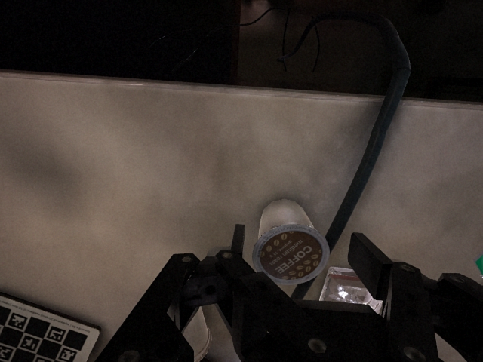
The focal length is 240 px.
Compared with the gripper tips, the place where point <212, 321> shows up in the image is lower.
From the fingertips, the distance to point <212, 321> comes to 16 cm.
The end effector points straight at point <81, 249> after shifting 19 cm to the left and 3 cm down.
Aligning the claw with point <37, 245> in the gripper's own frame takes 23 cm to the left and 3 cm down.
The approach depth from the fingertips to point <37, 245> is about 4 cm.
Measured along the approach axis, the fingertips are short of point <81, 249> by 4 cm.
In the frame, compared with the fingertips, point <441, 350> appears lower.
